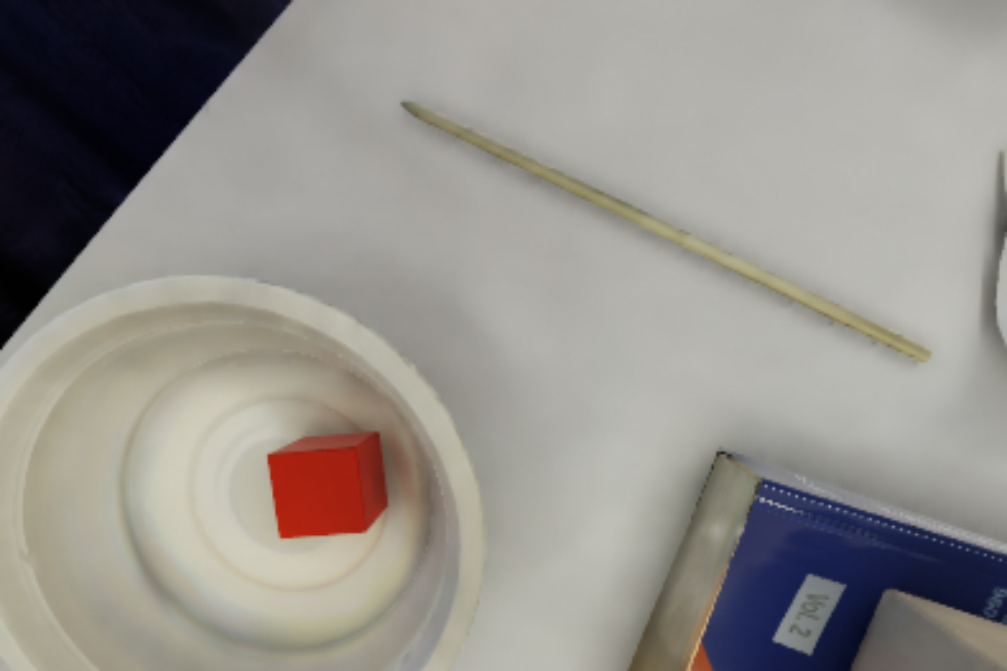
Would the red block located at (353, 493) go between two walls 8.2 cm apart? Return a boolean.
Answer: True
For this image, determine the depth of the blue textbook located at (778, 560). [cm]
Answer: Estimated at 20.1 cm.
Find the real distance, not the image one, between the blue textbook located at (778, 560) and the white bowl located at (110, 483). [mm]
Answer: Close to 228 mm.
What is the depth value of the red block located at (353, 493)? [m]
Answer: 0.203 m.
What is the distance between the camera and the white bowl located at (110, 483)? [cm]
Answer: Approximately 21.6 cm.
